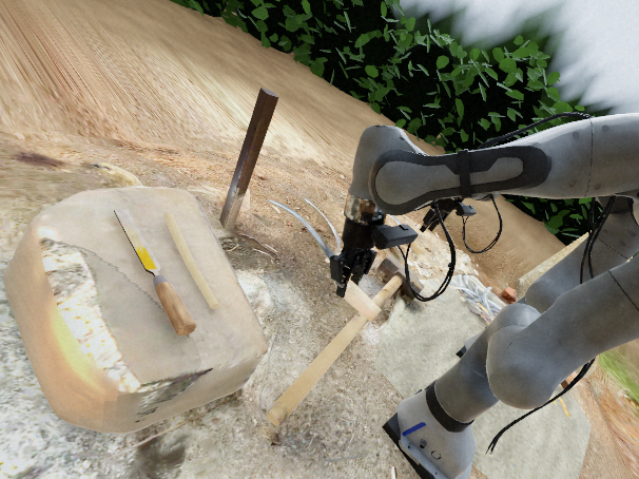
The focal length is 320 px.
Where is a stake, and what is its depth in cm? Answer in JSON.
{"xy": [256, 140], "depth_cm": 81.2}
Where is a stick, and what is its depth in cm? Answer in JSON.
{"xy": [211, 301], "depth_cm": 53.1}
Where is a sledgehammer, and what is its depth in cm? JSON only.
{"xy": [278, 410], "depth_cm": 63.6}
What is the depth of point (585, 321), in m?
0.491
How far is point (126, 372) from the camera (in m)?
0.411
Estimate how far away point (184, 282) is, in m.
0.548
